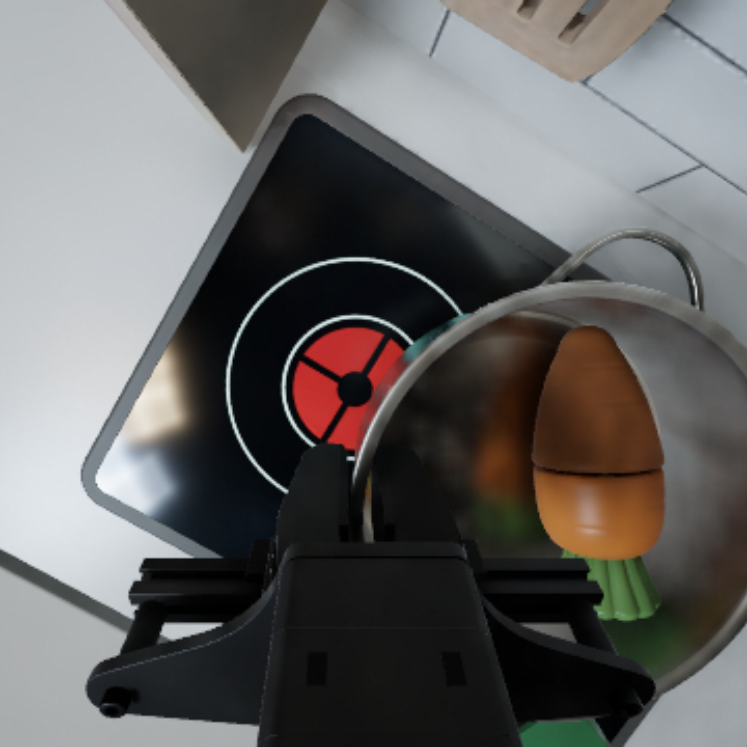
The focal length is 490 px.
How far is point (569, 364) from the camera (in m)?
0.153
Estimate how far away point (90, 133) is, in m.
0.194
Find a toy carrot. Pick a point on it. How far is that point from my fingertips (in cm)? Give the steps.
Where the fingertips would meet: pixel (359, 475), depth ≈ 14.6 cm
Toy carrot: pixel (615, 411), depth ≈ 14.3 cm
Forward = object depth - fingertip depth = 14.3 - 14.6 = -0.3 cm
Right of the fingertips ≈ 7.5 cm
Down from the fingertips ≈ -1.9 cm
Straight-line distance = √(forward² + right² + down²) = √((-0.3)² + 7.5² + (-1.9)²) = 7.7 cm
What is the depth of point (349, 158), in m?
0.192
